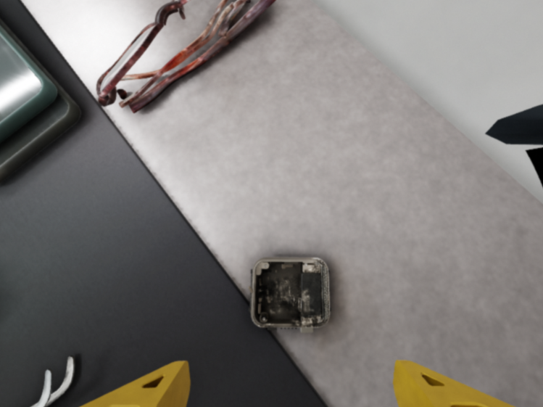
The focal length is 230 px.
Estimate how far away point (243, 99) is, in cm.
16.5
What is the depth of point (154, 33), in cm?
13.8
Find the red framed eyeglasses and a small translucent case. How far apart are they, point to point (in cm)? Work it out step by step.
Red framed eyeglasses: at (126, 59), depth ≈ 14.5 cm
Small translucent case: at (304, 306), depth ≈ 12.7 cm
Difference across the image ≈ 18.5 cm
Depth difference = 14.5 − 12.7 = 1.8 cm
Distance = √(difference across the image² + depth difference²) = √(18.5² + 1.8²) = 18.6 cm
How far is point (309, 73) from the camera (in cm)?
16.9
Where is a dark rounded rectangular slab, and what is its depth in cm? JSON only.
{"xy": [61, 109], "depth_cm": 15.2}
